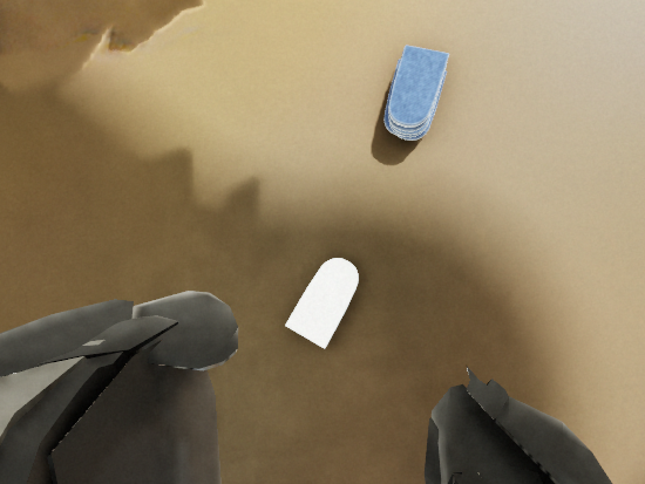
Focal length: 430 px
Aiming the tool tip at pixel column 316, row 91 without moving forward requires 0.004 metres to the left and 0.062 metres up.
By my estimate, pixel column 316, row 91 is 0.206 metres from the camera.
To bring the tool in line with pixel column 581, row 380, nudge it right.
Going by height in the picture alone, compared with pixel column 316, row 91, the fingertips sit lower.
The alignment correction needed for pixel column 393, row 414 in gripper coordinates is 0.027 metres to the right and 0.062 metres down.
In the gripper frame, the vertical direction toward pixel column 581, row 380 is down.
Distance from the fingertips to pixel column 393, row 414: 0.108 metres.
